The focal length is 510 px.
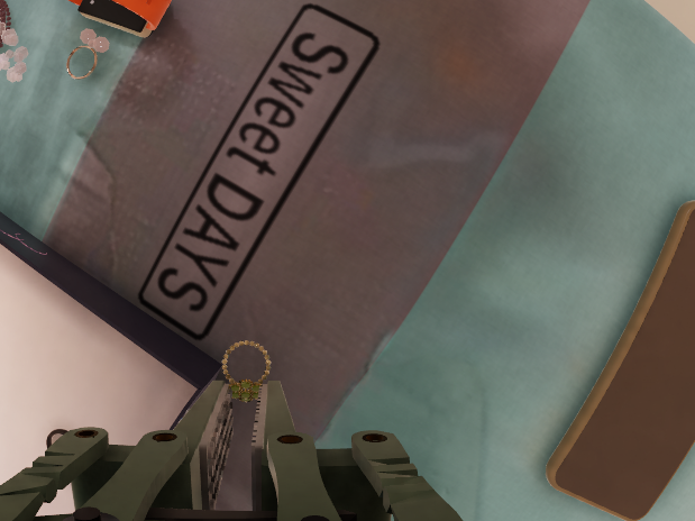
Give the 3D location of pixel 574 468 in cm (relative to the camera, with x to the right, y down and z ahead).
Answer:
(11.5, 9.8, 22.1)

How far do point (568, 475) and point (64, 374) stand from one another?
266 millimetres

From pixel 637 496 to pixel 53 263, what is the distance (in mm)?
322

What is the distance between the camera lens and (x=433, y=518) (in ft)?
0.248

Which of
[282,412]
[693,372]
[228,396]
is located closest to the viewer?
[282,412]

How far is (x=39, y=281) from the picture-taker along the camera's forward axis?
0.231 m

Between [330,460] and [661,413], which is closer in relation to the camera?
[330,460]

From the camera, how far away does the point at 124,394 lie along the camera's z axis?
0.234 m

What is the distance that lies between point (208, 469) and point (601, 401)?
0.187m

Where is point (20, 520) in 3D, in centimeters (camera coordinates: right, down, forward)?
(-5.3, 4.2, 6.4)

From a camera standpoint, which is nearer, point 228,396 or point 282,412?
point 282,412

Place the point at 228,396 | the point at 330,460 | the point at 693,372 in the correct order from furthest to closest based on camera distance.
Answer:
the point at 693,372 > the point at 228,396 > the point at 330,460

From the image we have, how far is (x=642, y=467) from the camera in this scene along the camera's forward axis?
22.0cm

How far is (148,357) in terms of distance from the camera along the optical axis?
0.762 feet

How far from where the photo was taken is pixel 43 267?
204mm

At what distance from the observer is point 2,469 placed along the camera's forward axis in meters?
0.243

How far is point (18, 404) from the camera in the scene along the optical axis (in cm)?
23.8

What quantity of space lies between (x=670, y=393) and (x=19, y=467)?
0.367 meters

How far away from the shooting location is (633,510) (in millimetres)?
222

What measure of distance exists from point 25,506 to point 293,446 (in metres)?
0.059

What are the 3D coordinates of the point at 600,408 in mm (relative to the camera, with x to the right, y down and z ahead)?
(123, 66, 218)

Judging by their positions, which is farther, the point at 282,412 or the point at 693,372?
the point at 693,372

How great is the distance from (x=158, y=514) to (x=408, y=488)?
0.046 metres
